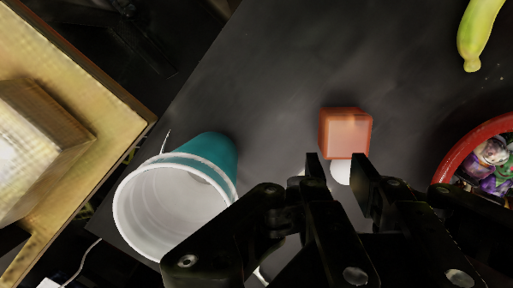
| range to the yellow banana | 265 millimeters |
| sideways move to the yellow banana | 150 millimeters to the right |
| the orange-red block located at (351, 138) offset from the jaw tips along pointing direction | 115 millimeters |
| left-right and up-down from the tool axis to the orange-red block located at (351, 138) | 39 millimeters to the right, 20 millimeters down |
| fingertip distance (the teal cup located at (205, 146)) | 144 millimeters |
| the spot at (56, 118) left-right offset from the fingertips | 263 millimeters to the left |
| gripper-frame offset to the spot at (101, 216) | 280 millimeters to the left, 154 millimeters down, 165 millimeters forward |
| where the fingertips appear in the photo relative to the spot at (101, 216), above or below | above |
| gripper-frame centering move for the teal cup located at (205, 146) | 104 millimeters to the left, 23 millimeters down |
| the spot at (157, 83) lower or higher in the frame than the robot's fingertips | higher |
